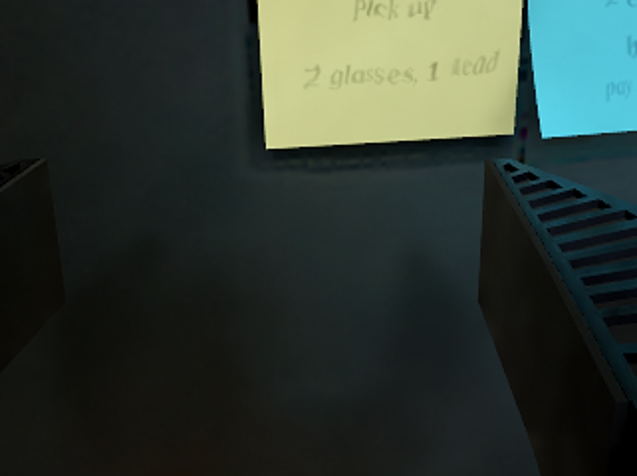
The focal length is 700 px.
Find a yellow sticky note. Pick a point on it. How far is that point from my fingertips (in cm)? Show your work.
Where the fingertips would meet: at (275, 212), depth ~ 13.3 cm
Yellow sticky note: at (368, 24), depth ~ 19.8 cm
Ahead = object depth - fingertip depth = 19.8 - 13.3 = 6.5 cm
Right of the fingertips ~ 1.8 cm
Down from the fingertips ~ -4.7 cm
Straight-line distance = sqrt(ahead**2 + right**2 + down**2) = sqrt(6.5**2 + 1.8**2 + (-4.7)**2) = 8.2 cm
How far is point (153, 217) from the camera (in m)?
0.215
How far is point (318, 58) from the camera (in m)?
0.199
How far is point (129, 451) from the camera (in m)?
0.248
